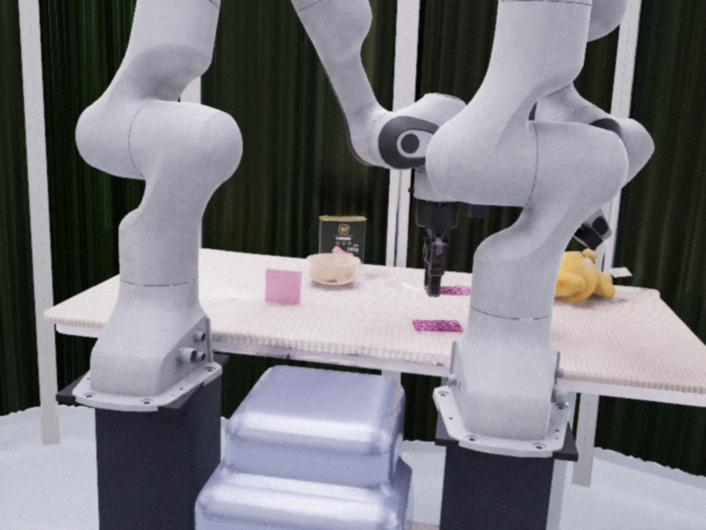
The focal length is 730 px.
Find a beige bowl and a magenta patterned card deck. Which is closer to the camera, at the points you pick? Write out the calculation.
Beige bowl: at (346, 270), depth ≈ 155.8 cm
Magenta patterned card deck: at (446, 325), depth ≈ 134.7 cm
Compare the depths: 134.7 < 155.8
Answer: magenta patterned card deck
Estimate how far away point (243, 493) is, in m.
0.852
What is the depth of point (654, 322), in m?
1.443
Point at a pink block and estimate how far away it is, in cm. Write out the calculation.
Position in the image: (276, 288)
Opposite edges: (265, 284), (300, 286)
Apparent size = √((300 - 265)² + (286 - 284)²) = 35 px
Physical size ≈ 7.0 cm
Distance from the camera = focal length · physical size / apparent size = 730 · 7.0 / 35 = 146.0 cm
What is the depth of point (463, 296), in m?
1.561
